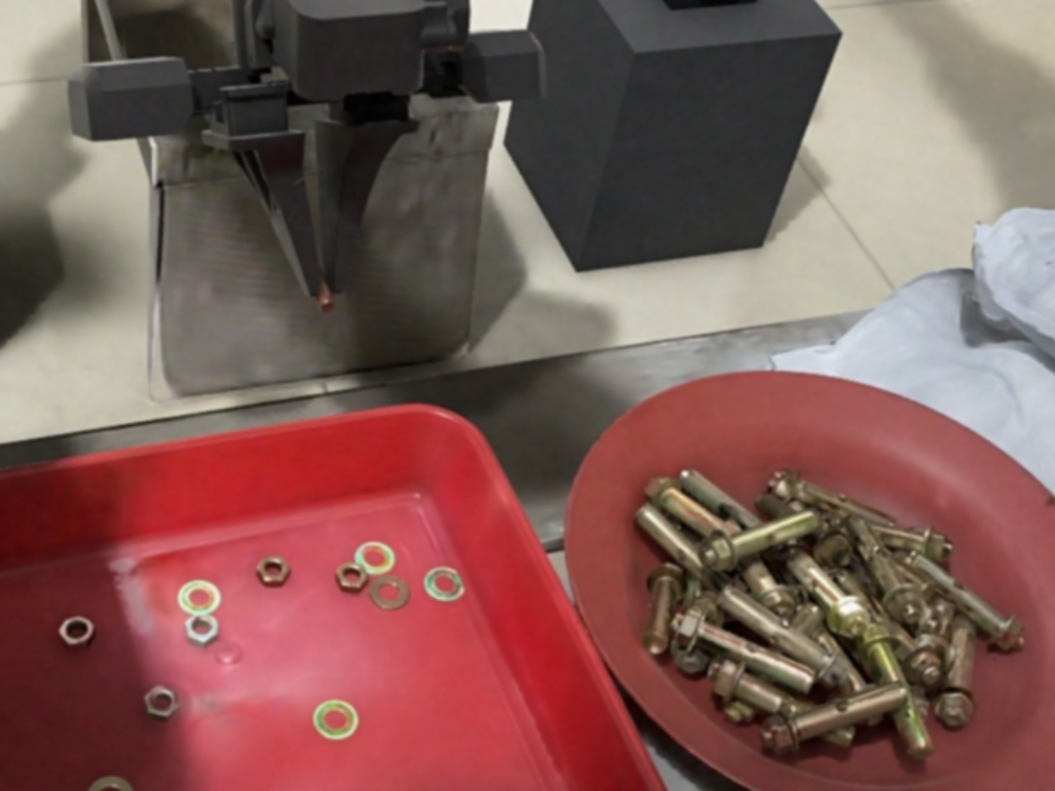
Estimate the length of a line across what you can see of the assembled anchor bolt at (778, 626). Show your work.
Actual size ≈ 5.5 cm
Edges: (728, 586), (847, 682)
Size in pixels = √((847 - 728)² + (682 - 586)²) = 153 px
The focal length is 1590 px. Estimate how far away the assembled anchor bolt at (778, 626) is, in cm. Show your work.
Distance from the camera = focal length · actual size / size in pixels = 1590 · 5.5 / 153 = 57.2 cm
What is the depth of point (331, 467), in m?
0.647
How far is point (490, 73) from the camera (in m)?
0.631
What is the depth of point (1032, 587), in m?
0.638
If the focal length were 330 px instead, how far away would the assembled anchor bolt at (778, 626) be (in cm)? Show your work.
Distance from the camera = focal length · actual size / size in pixels = 330 · 5.5 / 153 = 11.9 cm
